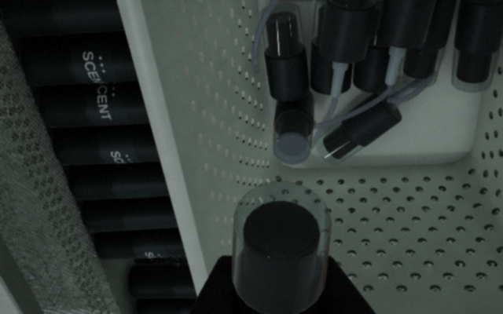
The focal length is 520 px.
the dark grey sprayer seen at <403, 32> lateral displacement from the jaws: Right: 0.054 metres
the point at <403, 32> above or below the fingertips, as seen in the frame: Above
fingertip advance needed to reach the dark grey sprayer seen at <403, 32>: 0.111 metres
